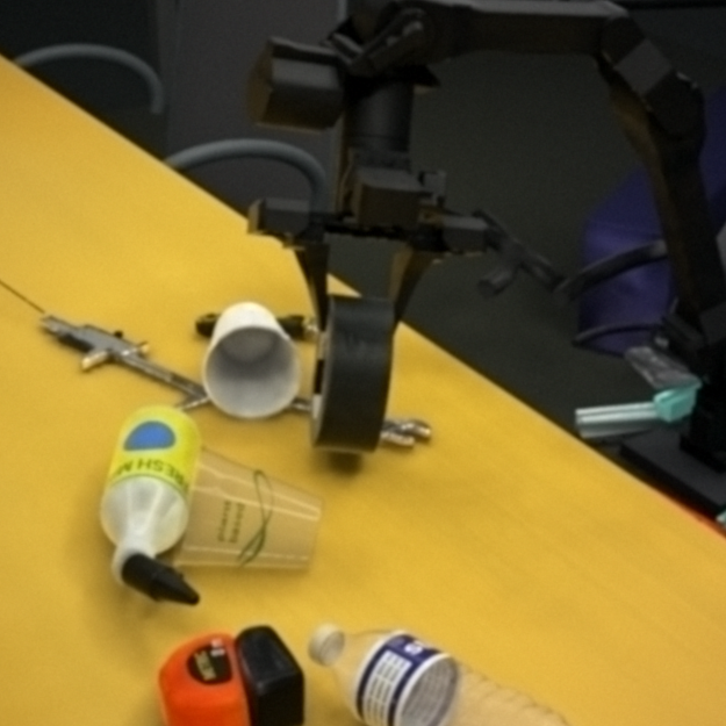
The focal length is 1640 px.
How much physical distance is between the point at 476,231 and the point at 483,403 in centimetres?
19.6

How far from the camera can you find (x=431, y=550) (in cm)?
123.4

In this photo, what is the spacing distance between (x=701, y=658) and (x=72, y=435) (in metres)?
0.568

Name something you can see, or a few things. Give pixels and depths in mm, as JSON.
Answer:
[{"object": "clear plastic cup", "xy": [273, 522], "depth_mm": 1175}, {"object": "black tape roll", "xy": [356, 364], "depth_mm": 1261}, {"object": "white paper cup", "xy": [253, 357], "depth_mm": 1506}, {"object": "silver caliper", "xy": [96, 349], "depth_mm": 1513}]

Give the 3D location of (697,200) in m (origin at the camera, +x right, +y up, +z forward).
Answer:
(0.292, 0.142, 1.433)

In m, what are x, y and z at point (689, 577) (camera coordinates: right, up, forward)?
(0.238, -0.157, 1.201)

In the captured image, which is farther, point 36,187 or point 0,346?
point 36,187

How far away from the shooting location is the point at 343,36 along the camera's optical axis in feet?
4.300

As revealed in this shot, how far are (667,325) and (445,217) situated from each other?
322 millimetres

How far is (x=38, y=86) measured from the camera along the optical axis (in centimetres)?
228.1

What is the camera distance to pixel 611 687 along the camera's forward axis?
1.087 m

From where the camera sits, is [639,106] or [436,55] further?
[639,106]

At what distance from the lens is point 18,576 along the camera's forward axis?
3.945ft

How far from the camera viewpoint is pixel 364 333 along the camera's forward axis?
4.167 ft

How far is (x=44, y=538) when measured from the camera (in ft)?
4.096

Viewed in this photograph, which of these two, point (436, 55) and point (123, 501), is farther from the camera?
point (436, 55)

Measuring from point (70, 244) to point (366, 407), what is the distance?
0.616 m

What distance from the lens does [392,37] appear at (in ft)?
4.106
